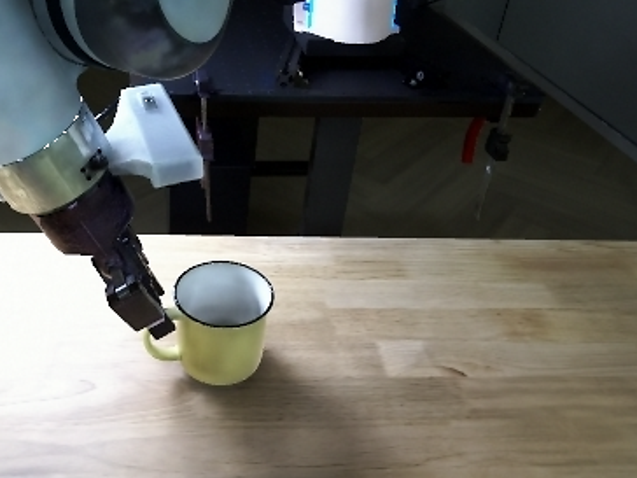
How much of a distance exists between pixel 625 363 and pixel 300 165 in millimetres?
1704

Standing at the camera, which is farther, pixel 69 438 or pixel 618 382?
pixel 618 382

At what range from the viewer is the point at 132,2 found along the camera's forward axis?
335mm

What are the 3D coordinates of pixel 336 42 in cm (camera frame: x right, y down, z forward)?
(2.8, -32.7, 102.5)

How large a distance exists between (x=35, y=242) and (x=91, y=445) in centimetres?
31.3

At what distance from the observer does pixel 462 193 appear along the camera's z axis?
2.418m

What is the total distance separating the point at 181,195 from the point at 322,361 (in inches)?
42.80

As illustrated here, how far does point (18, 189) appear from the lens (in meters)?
0.406

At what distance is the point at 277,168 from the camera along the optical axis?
7.516 feet

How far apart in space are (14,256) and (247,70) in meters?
0.487

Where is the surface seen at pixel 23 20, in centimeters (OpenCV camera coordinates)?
(-18.6, -13.8, 36.3)

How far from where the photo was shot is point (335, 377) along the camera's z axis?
0.645 m

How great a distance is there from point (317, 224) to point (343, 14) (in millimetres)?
389

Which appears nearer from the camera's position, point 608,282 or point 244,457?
point 244,457

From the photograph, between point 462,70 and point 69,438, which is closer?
point 69,438

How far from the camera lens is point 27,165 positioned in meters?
0.393

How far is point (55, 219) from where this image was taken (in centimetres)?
43.8

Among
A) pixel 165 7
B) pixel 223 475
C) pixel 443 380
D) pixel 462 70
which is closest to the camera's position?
pixel 165 7

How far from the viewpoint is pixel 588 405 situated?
66.9cm

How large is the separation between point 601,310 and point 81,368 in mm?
597

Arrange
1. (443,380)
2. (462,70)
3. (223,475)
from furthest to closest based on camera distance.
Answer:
(462,70), (443,380), (223,475)

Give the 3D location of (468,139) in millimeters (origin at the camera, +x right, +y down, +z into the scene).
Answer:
(263, -182, 1152)

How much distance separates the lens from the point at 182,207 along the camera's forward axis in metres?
1.675
